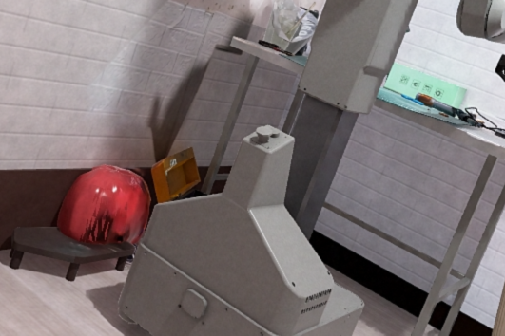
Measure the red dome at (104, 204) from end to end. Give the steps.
True span ≈ 27.9 cm
Edges: (64, 198), (149, 212)
Apparent span = √((149 − 64)² + (212 − 198)²) = 86 px
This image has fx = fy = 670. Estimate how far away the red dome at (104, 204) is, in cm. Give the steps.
Distance from the camera = focal length × true span / apparent span = 670 × 27.9 / 86 = 217.4 cm
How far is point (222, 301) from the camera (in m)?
1.602
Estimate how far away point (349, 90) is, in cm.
171.7
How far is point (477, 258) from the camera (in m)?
2.445
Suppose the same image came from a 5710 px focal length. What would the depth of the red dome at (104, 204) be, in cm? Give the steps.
Distance from the camera = focal length × true span / apparent span = 5710 × 27.9 / 86 = 1852.4 cm
